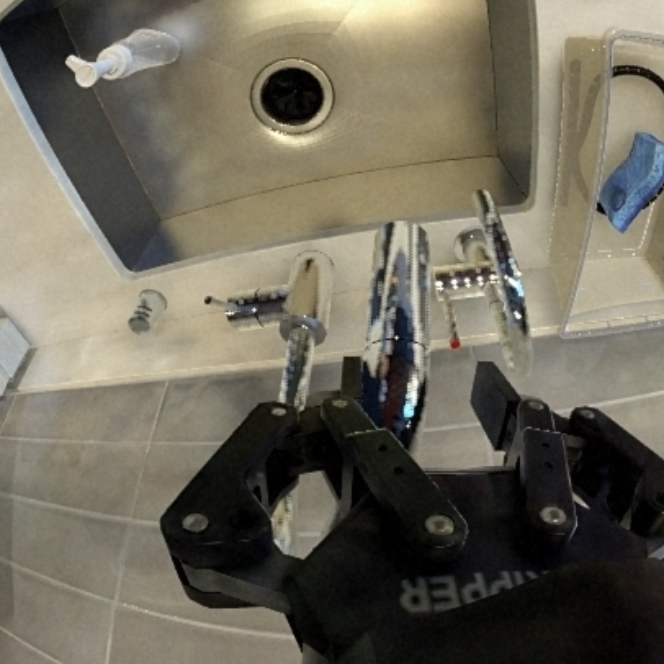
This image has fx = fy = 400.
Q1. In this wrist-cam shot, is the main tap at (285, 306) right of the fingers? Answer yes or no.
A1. No.

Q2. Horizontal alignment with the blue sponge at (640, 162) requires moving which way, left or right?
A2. Right, that's it.

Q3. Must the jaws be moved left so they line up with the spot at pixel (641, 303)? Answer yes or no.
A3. No.

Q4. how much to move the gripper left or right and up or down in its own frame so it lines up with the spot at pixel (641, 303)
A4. To line the gripper up with the spot at pixel (641, 303) in its own frame, it should move 0.340 m to the right and 0.025 m down.

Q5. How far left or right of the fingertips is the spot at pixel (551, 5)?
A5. Maybe 0.156 m to the right.

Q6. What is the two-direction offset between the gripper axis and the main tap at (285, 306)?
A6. In the gripper's frame, pointing the fingers straight at the main tap at (285, 306) calls for a shift of 0.096 m to the left and 0.043 m down.

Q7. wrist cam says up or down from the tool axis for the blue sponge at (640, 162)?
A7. Go up to aim at the blue sponge at (640, 162).

